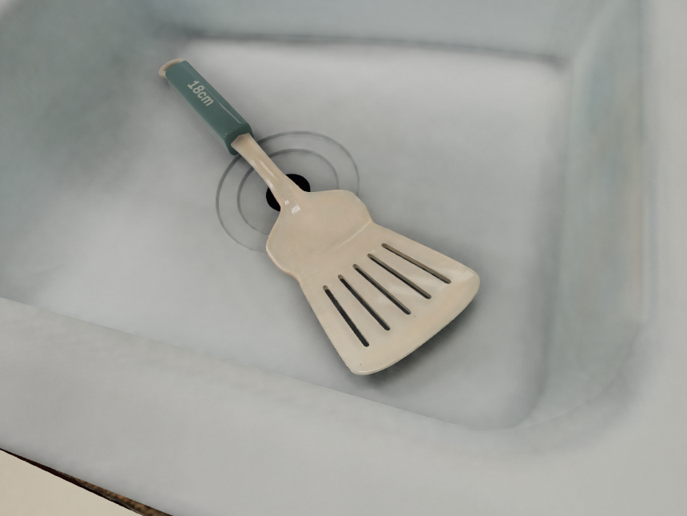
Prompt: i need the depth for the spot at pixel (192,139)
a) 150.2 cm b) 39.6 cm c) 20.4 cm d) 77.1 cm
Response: c) 20.4 cm

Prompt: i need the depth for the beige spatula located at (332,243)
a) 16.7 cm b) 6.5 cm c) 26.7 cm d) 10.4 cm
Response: a) 16.7 cm

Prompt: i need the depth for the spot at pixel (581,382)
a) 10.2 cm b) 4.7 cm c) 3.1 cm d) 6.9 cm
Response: a) 10.2 cm

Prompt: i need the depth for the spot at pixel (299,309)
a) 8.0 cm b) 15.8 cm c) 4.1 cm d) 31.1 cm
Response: b) 15.8 cm

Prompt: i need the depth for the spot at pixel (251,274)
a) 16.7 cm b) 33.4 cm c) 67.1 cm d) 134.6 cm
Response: a) 16.7 cm

